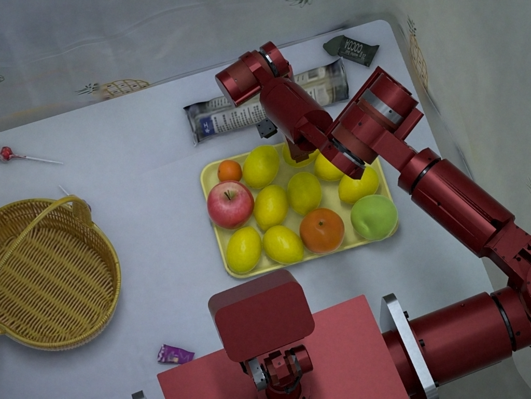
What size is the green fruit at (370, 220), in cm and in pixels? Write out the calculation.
Real size ~ 7.9 cm
Edges: (358, 233), (390, 200)
Apparent size = sqrt((390 - 358)**2 + (233 - 200)**2) = 46 px
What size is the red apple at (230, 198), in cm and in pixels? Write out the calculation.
Real size ~ 8.5 cm
Edges: (230, 180), (230, 230)
Apparent size = 230 - 180 = 50 px
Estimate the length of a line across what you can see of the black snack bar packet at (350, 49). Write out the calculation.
Real size ~ 8.7 cm
Edges: (327, 42), (374, 56)
Apparent size = sqrt((374 - 327)**2 + (56 - 42)**2) = 49 px
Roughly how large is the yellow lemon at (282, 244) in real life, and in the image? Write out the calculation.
Real size ~ 7.4 cm
Edges: (263, 235), (303, 255)
Apparent size = sqrt((303 - 263)**2 + (255 - 235)**2) = 45 px
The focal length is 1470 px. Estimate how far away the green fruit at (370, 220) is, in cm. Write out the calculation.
Depth = focal length * real size / apparent size = 1470 * 7.9 / 46 = 252.5 cm
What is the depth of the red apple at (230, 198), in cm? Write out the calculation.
Depth = focal length * real size / apparent size = 1470 * 8.5 / 50 = 249.9 cm
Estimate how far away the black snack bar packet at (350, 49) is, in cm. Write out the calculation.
Depth = focal length * real size / apparent size = 1470 * 8.7 / 49 = 261.0 cm
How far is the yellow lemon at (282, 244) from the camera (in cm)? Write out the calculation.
Depth = focal length * real size / apparent size = 1470 * 7.4 / 45 = 241.7 cm
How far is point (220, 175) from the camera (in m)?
2.531
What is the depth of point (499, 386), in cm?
316.5
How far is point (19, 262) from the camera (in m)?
2.524
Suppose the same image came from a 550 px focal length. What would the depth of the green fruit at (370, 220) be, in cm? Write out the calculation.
Depth = focal length * real size / apparent size = 550 * 7.9 / 46 = 94.5 cm
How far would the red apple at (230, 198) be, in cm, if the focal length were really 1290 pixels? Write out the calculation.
Depth = focal length * real size / apparent size = 1290 * 8.5 / 50 = 219.3 cm
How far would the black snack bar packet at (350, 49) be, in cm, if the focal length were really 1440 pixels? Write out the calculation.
Depth = focal length * real size / apparent size = 1440 * 8.7 / 49 = 255.7 cm
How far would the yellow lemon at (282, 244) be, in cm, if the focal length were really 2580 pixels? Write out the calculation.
Depth = focal length * real size / apparent size = 2580 * 7.4 / 45 = 424.3 cm
